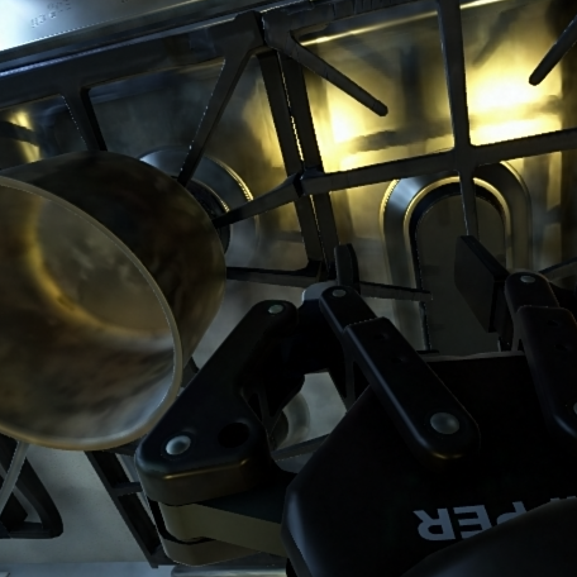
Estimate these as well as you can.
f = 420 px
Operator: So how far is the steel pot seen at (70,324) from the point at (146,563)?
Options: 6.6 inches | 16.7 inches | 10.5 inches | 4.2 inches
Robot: 16.7 inches
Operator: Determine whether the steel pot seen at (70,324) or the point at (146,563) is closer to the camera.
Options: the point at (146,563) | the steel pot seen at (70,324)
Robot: the steel pot seen at (70,324)
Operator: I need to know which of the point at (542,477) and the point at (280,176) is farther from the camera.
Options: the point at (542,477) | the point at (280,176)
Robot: the point at (280,176)
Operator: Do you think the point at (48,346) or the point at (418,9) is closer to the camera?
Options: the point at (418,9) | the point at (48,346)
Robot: the point at (418,9)
